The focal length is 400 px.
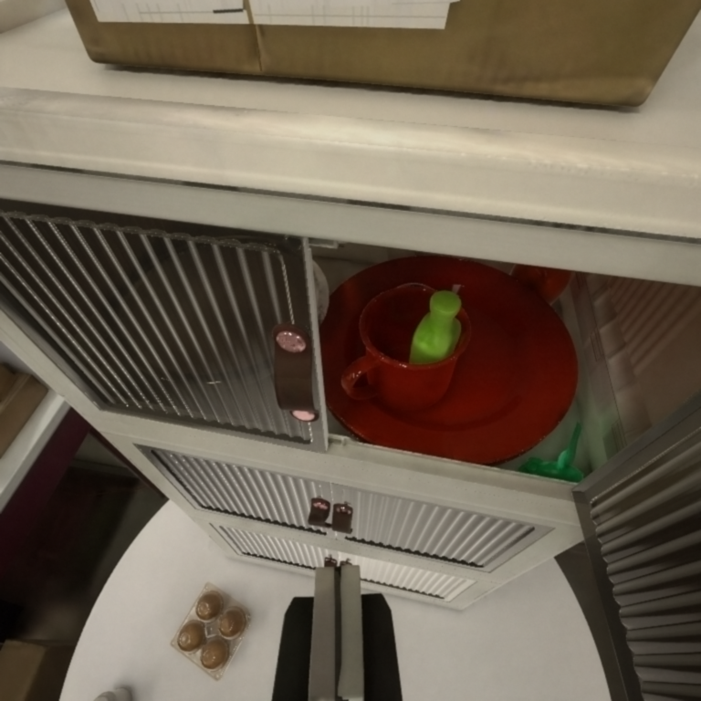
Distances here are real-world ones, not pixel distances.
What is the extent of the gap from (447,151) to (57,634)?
185.0 cm

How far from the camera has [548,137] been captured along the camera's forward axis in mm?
126

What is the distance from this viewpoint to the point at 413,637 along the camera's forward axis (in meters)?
0.713

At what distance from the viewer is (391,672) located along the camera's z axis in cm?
7.7

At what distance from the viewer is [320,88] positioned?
185mm

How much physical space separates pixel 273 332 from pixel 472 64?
5.72 inches

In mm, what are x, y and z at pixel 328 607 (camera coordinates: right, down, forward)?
(-5, 56, 87)

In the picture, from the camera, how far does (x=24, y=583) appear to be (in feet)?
4.633

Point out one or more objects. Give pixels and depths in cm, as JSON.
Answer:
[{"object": "red mug", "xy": [394, 330], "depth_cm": 39.4}]

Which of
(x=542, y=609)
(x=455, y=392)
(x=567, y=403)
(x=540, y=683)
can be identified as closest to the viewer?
(x=567, y=403)

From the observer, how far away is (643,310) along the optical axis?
318 millimetres

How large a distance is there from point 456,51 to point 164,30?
127mm

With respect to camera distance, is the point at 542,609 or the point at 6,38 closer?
the point at 6,38

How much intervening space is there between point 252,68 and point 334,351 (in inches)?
10.09

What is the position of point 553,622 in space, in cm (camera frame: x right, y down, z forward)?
(36.8, 49.4, 72.7)

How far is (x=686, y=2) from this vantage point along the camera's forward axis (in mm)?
138

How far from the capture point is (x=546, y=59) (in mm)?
158

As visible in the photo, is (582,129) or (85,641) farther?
(85,641)
